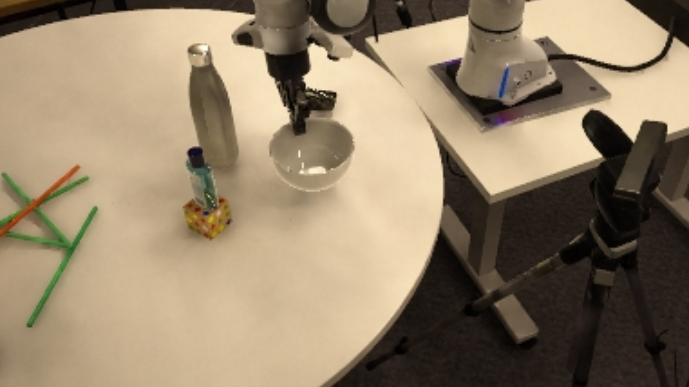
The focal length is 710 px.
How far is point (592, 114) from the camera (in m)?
1.098
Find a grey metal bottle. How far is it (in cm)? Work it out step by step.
Pixel: (207, 116)
Opposite edges: (193, 118), (231, 111)
Span in the image = √((231 − 193)² + (118 − 111)²) = 39 px
Real span ≈ 6.6 cm
Distance from the camera = focal length × real span ÷ span in the image = 710 × 6.6 ÷ 39 = 120.2 cm
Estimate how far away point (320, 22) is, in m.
1.093
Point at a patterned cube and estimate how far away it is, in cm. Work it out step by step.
Pixel: (219, 217)
Opposite edges: (186, 222), (231, 213)
Span in the image = √((231 − 186)² + (222 − 213)²) = 46 px
Real span ≈ 7.6 cm
Distance from the camera = focal length × real span ÷ span in the image = 710 × 7.6 ÷ 46 = 117.3 cm
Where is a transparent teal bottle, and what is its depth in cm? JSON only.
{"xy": [201, 190], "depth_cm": 116.5}
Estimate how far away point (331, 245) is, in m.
1.227
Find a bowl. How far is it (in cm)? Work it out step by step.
Pixel: (302, 156)
Opposite edges: (269, 154), (354, 154)
Span in the image = 354 − 269 = 85 px
Real span ≈ 15.3 cm
Distance from the camera = focal length × real span ÷ span in the image = 710 × 15.3 ÷ 85 = 127.8 cm
